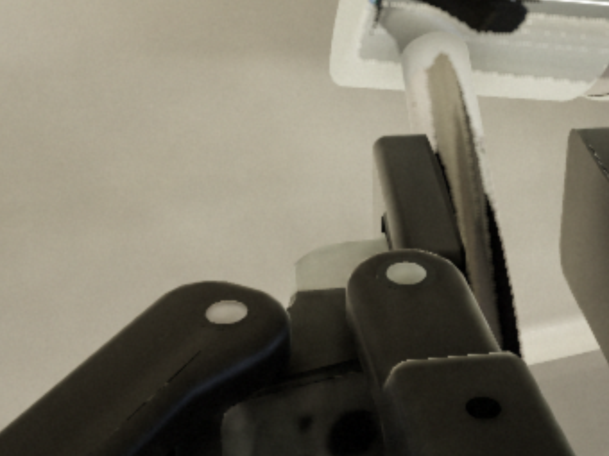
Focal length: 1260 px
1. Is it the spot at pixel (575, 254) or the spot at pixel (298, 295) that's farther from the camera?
The spot at pixel (575, 254)
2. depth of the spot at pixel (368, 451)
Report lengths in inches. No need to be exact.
5 inches
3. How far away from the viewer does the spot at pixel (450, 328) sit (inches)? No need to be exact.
5 inches
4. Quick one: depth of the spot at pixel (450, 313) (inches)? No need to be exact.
5 inches
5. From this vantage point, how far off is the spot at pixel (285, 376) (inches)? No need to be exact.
5 inches
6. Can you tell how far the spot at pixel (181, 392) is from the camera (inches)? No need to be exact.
4 inches
